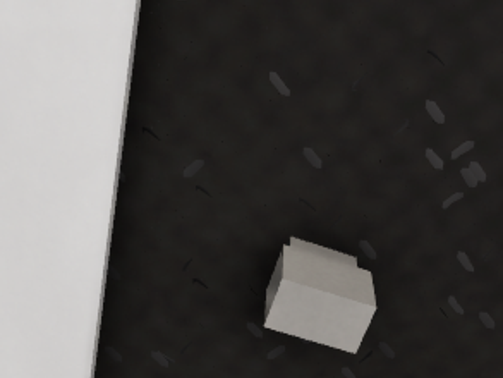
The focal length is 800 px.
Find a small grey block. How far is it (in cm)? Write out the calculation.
Location: (308, 277)
Edges: (271, 279), (373, 313)
Apparent size = sqrt((373 - 271)^2 + (313 - 279)^2) = 108 px
Real size ≈ 2.4 cm
Distance from the camera = focal length * real size / apparent size = 800 * 2.4 / 108 = 17.8 cm
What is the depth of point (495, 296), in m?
0.196
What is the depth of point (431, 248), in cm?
18.9
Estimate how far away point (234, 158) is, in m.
0.178
